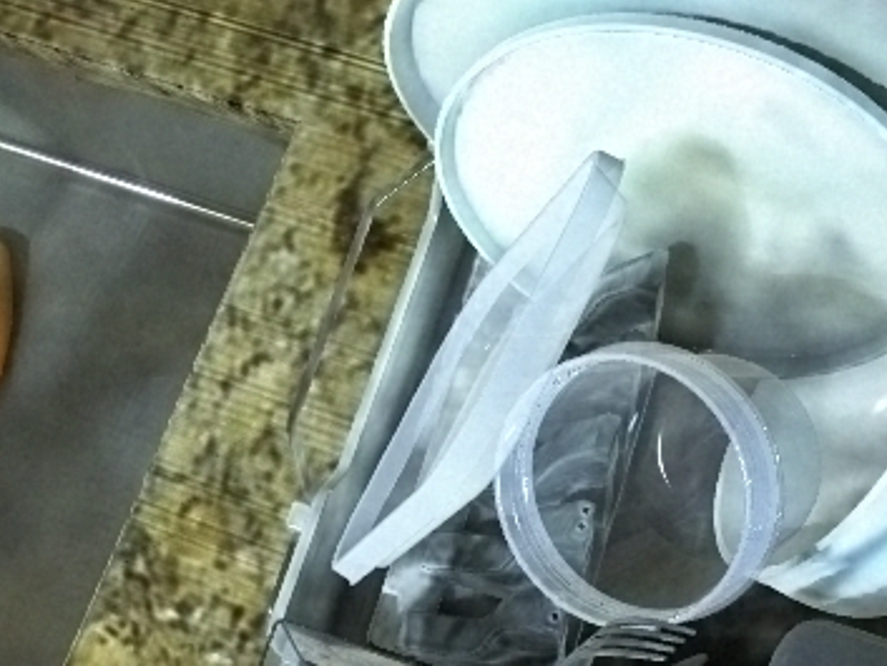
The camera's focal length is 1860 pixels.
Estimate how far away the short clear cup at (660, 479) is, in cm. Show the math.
True size ≈ 11.1 cm
Endpoints: (583, 620), (728, 356)
Size in the image = √((728 − 583)² + (620 − 356)²) = 301 px
Distance from the camera = focal length × true size ÷ size in the image = 1860 × 11.1 ÷ 301 = 68.6 cm
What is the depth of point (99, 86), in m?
1.021
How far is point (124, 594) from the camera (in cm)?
87.8
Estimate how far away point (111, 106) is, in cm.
104.0
